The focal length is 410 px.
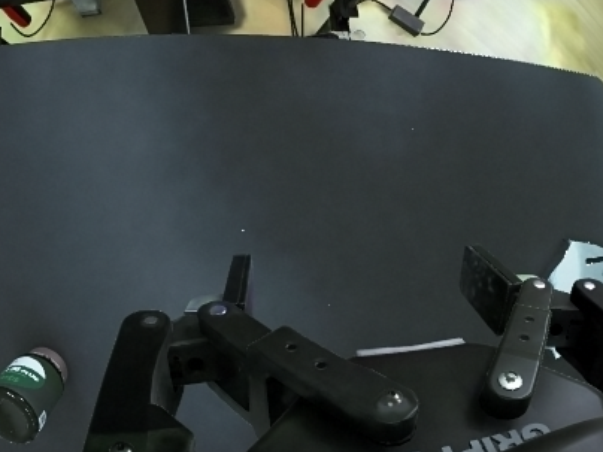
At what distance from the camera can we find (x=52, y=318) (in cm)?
38.9

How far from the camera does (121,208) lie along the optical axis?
0.392 m

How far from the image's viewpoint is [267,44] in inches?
15.87

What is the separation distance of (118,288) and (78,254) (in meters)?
0.056

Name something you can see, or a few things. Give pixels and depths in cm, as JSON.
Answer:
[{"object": "green bottle", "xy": [41, 378], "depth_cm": 32.9}]

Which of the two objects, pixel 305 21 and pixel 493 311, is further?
pixel 305 21

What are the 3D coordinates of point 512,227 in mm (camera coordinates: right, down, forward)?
(281, 9, 497)

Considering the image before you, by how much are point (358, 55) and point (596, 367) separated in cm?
40.4

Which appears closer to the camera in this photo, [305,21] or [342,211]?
[342,211]

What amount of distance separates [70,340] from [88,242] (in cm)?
11.8

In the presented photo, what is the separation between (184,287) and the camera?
1.365ft

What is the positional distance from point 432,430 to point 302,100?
38.8 centimetres

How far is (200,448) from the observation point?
1.451ft

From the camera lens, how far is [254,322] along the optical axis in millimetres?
106

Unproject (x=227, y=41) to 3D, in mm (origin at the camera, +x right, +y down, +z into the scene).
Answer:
(-78, -193, 394)

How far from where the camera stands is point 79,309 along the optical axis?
0.394 meters

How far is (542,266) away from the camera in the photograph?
518 mm

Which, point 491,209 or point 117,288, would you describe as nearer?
point 117,288
